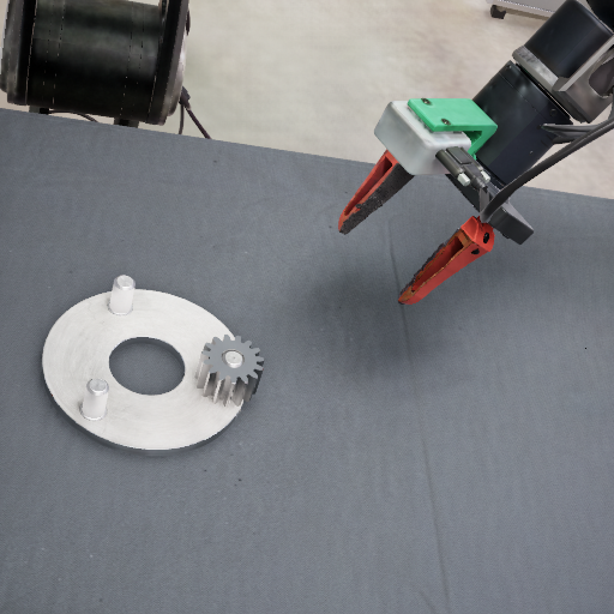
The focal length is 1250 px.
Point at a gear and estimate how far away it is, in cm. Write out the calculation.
Location: (217, 380)
Edge pixels: (219, 400), (240, 335)
Size in the image = √((240 − 219)² + (400 − 335)²) = 68 px
Physical size ≈ 4.5 cm
Distance from the camera = focal length × physical size ÷ size in the image = 1250 × 4.5 ÷ 68 = 82.7 cm
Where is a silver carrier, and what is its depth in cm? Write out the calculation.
Location: (89, 342)
Edge pixels: (49, 333), (239, 412)
Size in the image = √((239 − 49)² + (412 − 333)²) = 206 px
Physical size ≈ 13.7 cm
Distance from the camera = focal length × physical size ÷ size in the image = 1250 × 13.7 ÷ 206 = 83.1 cm
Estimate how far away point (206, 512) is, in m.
0.774
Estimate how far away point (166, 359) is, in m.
0.850
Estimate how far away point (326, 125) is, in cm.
255.1
